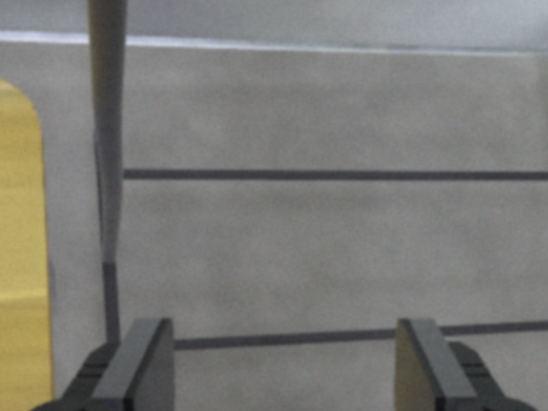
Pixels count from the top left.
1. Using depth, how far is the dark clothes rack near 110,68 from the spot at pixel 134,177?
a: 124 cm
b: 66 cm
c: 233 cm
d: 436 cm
b
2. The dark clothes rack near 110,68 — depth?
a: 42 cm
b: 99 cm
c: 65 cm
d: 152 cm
a
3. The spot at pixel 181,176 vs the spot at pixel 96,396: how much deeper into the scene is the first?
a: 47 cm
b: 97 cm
b
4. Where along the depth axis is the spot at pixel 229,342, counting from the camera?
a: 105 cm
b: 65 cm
a
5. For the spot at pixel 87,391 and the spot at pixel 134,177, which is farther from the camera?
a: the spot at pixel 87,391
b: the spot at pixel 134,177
b
